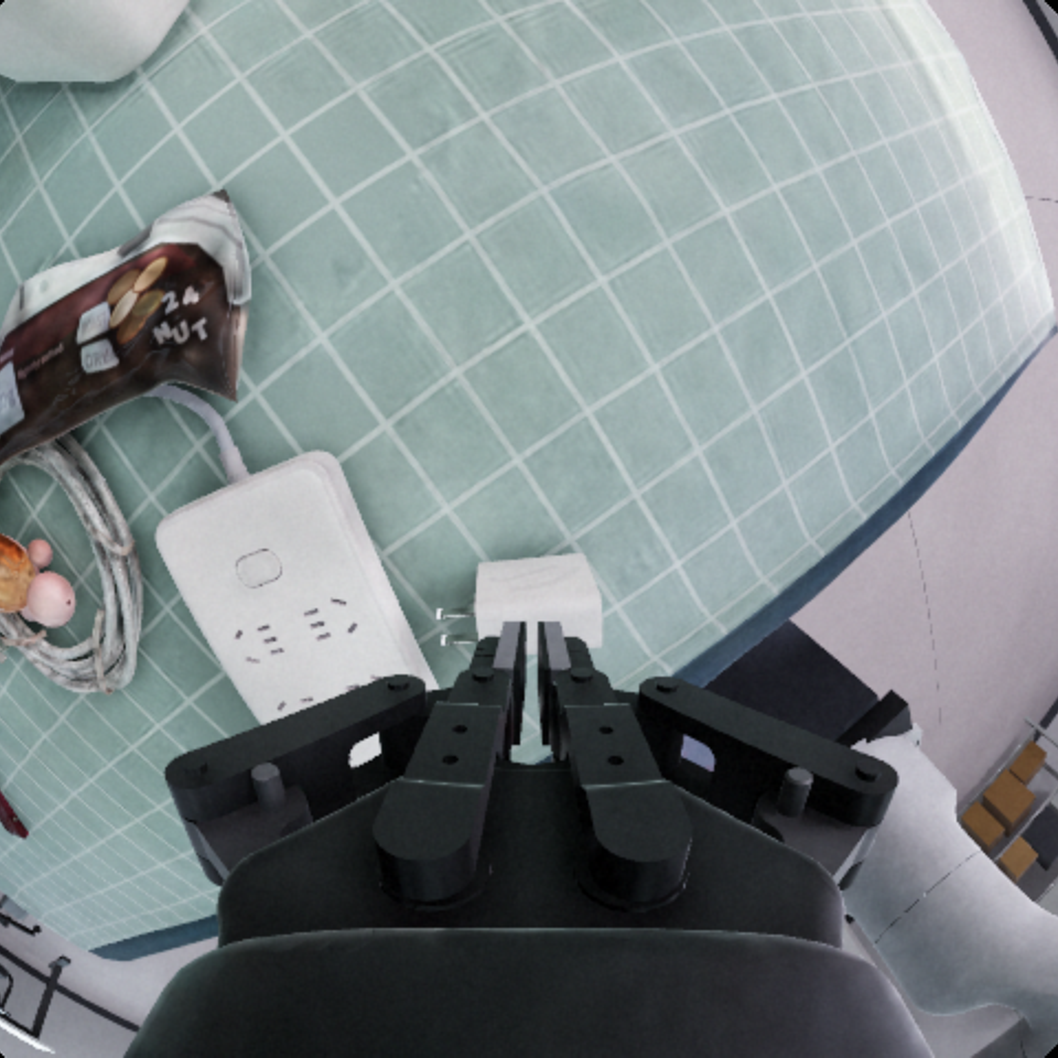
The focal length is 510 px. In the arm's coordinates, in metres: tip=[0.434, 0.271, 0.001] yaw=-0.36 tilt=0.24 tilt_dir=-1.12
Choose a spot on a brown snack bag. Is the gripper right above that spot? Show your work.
Brown snack bag: pixel (142, 340)
Where the gripper would land: (495, 543)
Gap right in the picture ~ -0.143 m
Gap up in the picture ~ 0.105 m
Picture right, in the arm's axes = (cos(yaw), sin(yaw)) = (cos(-0.36), sin(-0.36)) = (0.936, -0.352)
Picture up, in the arm's axes = (-sin(yaw), cos(yaw)) = (0.352, 0.936)
Move = gap right * picture right + gap up * picture up = -0.143 * (0.936, -0.352) + 0.105 * (0.352, 0.936) = (-0.097, 0.149) m
New position = tip + move = (0.434, 0.271) + (-0.097, 0.149) = (0.337, 0.420) m
Distance to move = sqrt((-0.097)**2 + 0.149**2) = 0.178 m
Lined up (within 0.02 m)? 0.178 >= 0.02, so no
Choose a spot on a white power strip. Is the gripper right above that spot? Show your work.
White power strip: pixel (270, 567)
Where the gripper would land: (495, 543)
Gap right in the picture ~ -0.099 m
Gap up in the picture ~ 0.007 m (measured in the arm's xy plane; from this camera angle, the point appears below the landing spot)
Picture right, in the arm's axes = (cos(yaw), sin(yaw)) = (cos(-0.36), sin(-0.36)) = (0.936, -0.352)
Picture up, in the arm's axes = (-sin(yaw), cos(yaw)) = (0.352, 0.936)
Move = gap right * picture right + gap up * picture up = -0.099 * (0.936, -0.352) + 0.007 * (0.352, 0.936) = (-0.090, 0.041) m
New position = tip + move = (0.434, 0.271) + (-0.090, 0.041) = (0.344, 0.312) m
Distance to move = sqrt((-0.090)**2 + 0.041**2) = 0.099 m
Lined up (within 0.02 m)? 0.099 >= 0.02, so no
